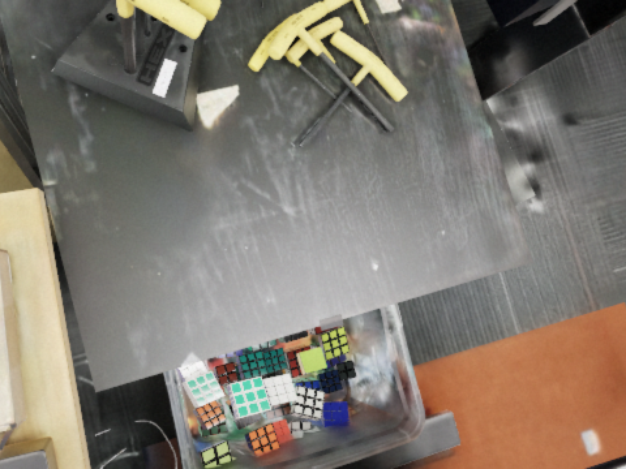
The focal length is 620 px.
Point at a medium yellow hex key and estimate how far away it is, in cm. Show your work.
Position in the image: (371, 64)
Edge pixels: (352, 82), (376, 57)
Apparent size = sqrt((376 - 352)^2 + (82 - 57)^2) = 35 px
Real size ≈ 4.0 cm
Distance from the camera = focal length * real size / apparent size = 620 * 4.0 / 35 = 70.9 cm
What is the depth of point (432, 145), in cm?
69.6
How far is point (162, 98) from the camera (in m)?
0.61
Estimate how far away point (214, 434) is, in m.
1.28
